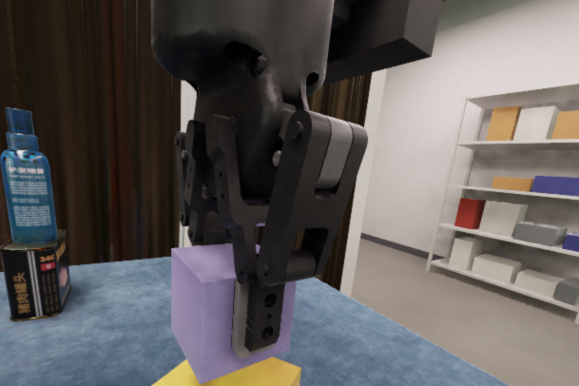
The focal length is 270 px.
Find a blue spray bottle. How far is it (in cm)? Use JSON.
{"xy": [36, 217], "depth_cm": 31.7}
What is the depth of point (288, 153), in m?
0.083
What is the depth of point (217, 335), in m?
0.122
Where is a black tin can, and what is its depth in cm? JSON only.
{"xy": [39, 265], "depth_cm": 30.9}
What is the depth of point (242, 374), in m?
0.172
